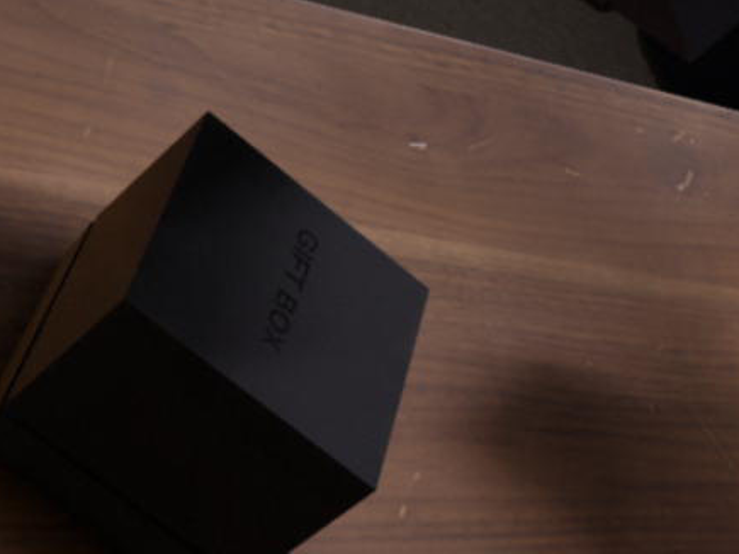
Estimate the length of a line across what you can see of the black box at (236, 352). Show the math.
True span ≈ 10.4 cm
Edges: (130, 499), (337, 214)
Span in pixels = √((337 - 130)² + (499 - 214)²) = 352 px
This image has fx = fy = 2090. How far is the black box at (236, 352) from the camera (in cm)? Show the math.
Depth = focal length × true span / span in pixels = 2090 × 10.4 / 352 = 61.8 cm
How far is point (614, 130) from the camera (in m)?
0.922
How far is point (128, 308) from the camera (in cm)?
54.4
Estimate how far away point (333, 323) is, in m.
0.591
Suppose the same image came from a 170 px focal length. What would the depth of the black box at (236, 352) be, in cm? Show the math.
Depth = focal length × true span / span in pixels = 170 × 10.4 / 352 = 5.0 cm
